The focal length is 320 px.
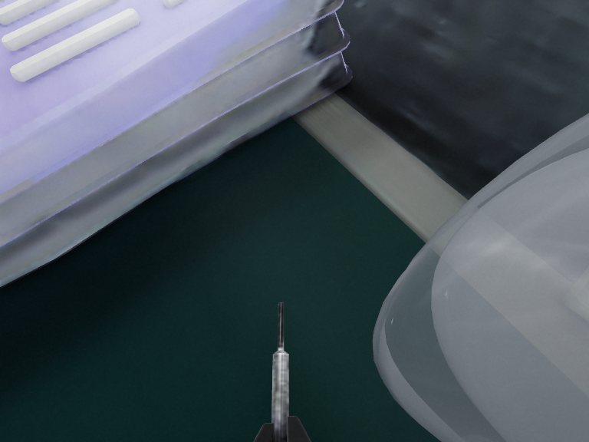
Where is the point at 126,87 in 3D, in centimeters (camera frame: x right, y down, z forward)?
(-9.3, -7.4, 17.4)

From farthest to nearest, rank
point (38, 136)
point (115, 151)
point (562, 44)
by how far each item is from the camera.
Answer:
point (562, 44), point (115, 151), point (38, 136)

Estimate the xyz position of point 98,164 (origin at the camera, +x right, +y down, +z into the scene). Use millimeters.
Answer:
(-125, -36, 202)

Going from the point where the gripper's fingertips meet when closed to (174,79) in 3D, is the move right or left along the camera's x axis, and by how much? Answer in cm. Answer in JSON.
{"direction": "left", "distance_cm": 6.7}

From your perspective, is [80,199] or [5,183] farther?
[80,199]

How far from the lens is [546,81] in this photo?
0.242 metres

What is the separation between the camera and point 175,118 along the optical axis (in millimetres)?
209

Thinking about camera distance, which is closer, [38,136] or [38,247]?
[38,136]

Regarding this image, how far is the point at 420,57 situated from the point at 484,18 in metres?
0.074

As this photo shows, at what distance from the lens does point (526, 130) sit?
0.740ft

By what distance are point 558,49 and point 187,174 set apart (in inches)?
12.27

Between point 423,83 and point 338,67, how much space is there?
7.2 cm

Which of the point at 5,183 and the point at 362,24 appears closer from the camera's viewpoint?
the point at 5,183

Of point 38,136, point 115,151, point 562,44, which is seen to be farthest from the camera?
point 562,44

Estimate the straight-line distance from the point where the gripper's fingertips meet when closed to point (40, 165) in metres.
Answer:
0.188

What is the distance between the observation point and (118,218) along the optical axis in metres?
0.231

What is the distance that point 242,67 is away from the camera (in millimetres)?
212

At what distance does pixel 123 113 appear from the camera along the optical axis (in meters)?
0.184

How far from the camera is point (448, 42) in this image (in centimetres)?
27.6

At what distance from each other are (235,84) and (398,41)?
0.543ft

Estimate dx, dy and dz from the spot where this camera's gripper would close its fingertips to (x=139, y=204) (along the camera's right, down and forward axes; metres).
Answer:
(-0.110, -0.079, 0.136)

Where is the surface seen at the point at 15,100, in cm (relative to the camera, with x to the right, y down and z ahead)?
(-16.5, -7.1, 18.7)

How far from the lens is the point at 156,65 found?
176mm

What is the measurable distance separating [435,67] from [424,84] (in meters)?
0.021

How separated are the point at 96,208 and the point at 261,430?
198 mm

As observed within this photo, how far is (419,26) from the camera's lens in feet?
0.951
